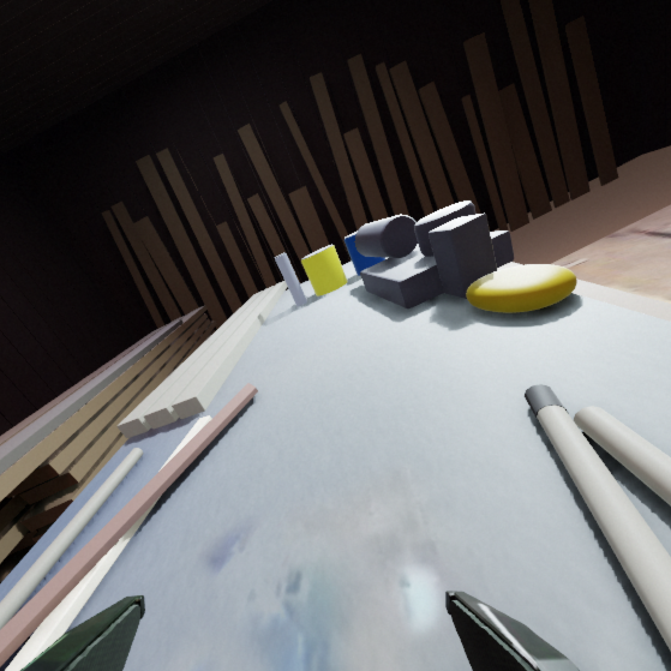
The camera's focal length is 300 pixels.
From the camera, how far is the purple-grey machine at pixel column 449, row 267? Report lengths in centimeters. about 45.5 cm
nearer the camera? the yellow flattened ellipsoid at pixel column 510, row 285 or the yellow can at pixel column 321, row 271 the yellow flattened ellipsoid
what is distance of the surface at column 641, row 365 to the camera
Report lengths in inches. about 9.4 in
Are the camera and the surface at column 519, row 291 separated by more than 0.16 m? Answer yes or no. yes
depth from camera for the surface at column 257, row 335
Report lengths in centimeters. about 75.4 cm
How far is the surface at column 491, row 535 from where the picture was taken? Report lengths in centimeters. about 16.1 cm
